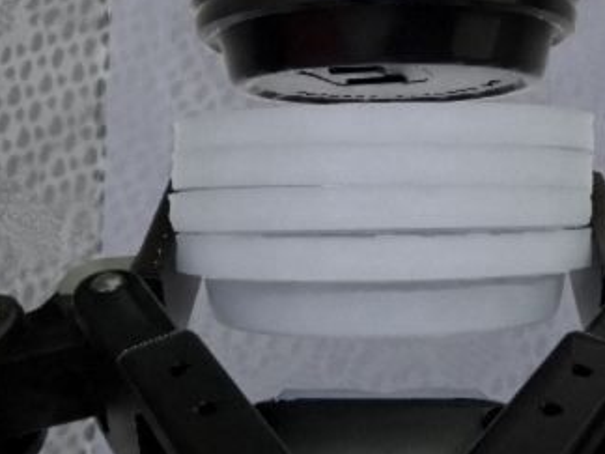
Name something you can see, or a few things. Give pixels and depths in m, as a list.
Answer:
- white lids (398, 241): 0.151 m

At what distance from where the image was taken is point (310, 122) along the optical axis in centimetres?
15.3

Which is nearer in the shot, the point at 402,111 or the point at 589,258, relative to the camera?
the point at 402,111

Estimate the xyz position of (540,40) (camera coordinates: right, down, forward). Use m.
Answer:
(0.047, -0.037, 0.185)

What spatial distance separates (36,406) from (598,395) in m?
0.089

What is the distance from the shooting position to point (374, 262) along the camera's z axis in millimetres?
151

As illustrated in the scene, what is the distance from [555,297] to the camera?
0.575 feet

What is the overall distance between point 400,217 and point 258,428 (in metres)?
0.041

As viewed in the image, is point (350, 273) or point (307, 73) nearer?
point (350, 273)

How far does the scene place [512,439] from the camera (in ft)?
0.402

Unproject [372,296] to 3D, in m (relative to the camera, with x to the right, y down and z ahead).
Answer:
(0.012, 0.011, 0.158)

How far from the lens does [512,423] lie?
0.410ft

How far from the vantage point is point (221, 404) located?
0.431ft

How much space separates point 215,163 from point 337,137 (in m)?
0.024

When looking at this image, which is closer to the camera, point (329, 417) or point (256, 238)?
point (329, 417)

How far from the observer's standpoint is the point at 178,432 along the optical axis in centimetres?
12.8

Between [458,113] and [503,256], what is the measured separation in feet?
0.080

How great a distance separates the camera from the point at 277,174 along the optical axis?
0.512 ft
